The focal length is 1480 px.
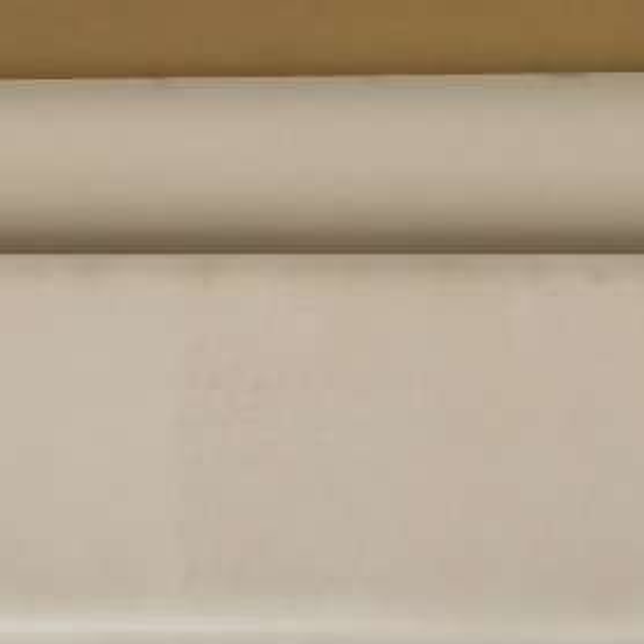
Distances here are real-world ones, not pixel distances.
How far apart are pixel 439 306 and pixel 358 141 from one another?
0.075 feet

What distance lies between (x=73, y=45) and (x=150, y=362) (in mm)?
30

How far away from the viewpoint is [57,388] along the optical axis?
95 millimetres

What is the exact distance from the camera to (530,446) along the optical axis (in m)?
0.096

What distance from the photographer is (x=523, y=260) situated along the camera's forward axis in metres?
0.101

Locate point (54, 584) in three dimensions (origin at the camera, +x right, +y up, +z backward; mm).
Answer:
(-17, -16, -91)

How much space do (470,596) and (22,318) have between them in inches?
1.34

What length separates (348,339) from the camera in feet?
0.322

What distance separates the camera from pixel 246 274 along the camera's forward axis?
0.099 meters

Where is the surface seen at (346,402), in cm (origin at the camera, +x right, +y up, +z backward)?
(0.2, -0.5, -9.6)

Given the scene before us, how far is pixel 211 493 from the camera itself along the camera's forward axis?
94 mm

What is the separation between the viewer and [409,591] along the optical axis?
9.2cm

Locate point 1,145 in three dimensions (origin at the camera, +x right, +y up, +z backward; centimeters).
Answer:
(-2.5, 1.4, -11.5)

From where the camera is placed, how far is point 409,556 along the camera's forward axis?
93mm

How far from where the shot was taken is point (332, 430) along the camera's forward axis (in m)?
0.096

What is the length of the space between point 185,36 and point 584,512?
0.152ft
